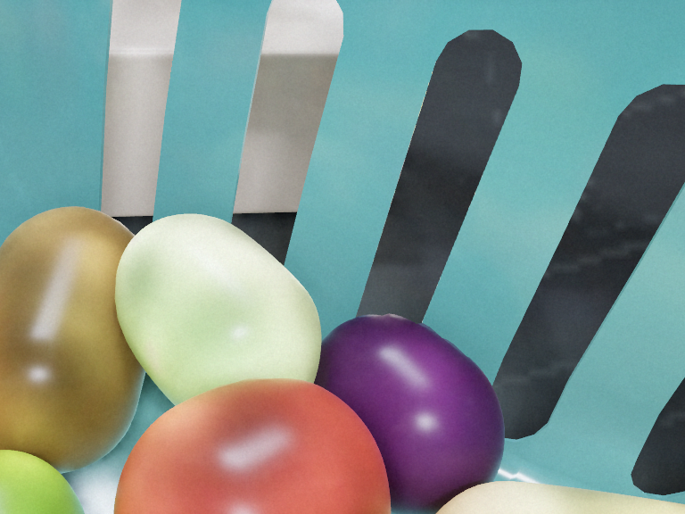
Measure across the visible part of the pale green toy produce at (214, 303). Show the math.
Real size: about 3.6 cm
Edges: (117, 319), (305, 289)
Size in pixels = sqrt((305 - 117)^2 + (319 - 289)^2) = 190 px
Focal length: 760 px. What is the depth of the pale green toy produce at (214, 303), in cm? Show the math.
Depth = focal length * real size / size in pixels = 760 * 3.6 / 190 = 14.4 cm
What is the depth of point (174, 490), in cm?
11.1
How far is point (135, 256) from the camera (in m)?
0.14
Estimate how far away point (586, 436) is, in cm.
15.8
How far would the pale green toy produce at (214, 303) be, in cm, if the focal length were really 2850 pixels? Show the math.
Depth = focal length * real size / size in pixels = 2850 * 3.6 / 190 = 54.0 cm
